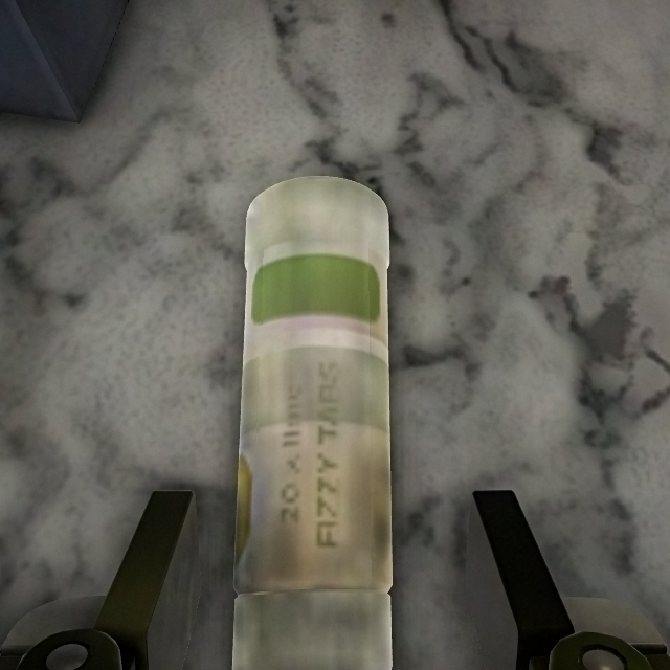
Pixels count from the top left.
What's the lateral misalignment of the spot at pixel [54, 253] relative to the jaws (cm)?
Left: 6.6 cm.

You're looking through the wrist camera. How would you move to aim straight at the spot at pixel [506, 384] (cm)?
Right: 3.7 cm, up: 1.3 cm.

how far ahead of the gripper tips is the spot at pixel [54, 253] along its axis
I need it in cm.
Approx. 5.8 cm.

Give the fingertip-relative position of the spot at pixel [438, 293], gripper frame. I need it in cm.
Right: 2.4 cm, up: 3.0 cm, forward: 5.1 cm.

